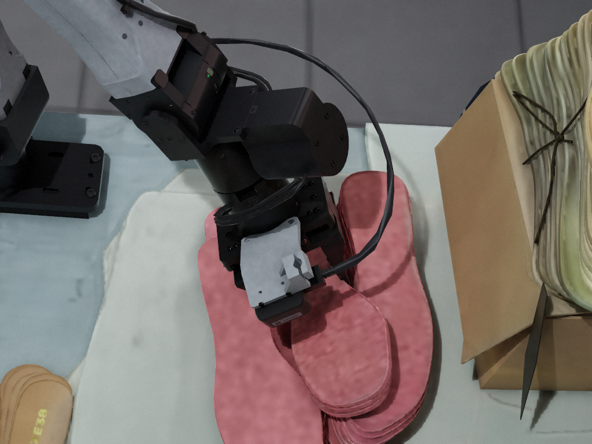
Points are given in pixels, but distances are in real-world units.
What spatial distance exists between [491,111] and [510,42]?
1249 millimetres

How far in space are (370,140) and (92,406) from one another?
15.29 inches

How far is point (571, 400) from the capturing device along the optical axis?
3.615ft

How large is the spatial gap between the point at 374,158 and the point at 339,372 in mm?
278

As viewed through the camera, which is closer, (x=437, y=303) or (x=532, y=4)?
(x=437, y=303)

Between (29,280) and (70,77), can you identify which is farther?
(70,77)

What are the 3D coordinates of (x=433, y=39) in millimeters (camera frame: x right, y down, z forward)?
(257, -340, 2236)

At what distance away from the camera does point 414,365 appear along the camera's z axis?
104.3cm

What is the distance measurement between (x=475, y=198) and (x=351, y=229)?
4.71 inches

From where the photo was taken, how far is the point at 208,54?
36.05 inches

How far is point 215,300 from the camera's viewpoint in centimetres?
107.8

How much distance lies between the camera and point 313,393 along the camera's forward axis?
39.76 inches

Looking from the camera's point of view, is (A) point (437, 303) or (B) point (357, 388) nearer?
(B) point (357, 388)

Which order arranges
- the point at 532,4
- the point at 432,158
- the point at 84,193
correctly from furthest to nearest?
the point at 532,4 > the point at 432,158 > the point at 84,193

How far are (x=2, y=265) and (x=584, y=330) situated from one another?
53.0cm

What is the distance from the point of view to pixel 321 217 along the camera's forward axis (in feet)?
3.25

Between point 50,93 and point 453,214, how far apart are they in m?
1.19

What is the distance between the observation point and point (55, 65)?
6.993ft

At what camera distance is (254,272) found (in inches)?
38.29

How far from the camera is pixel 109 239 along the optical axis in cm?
114.0

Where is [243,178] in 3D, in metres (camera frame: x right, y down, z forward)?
(-0.042, -0.035, 0.962)

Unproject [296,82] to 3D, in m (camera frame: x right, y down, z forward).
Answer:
(0.001, -0.252, 2.161)

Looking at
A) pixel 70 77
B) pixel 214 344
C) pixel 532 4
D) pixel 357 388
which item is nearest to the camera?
pixel 357 388
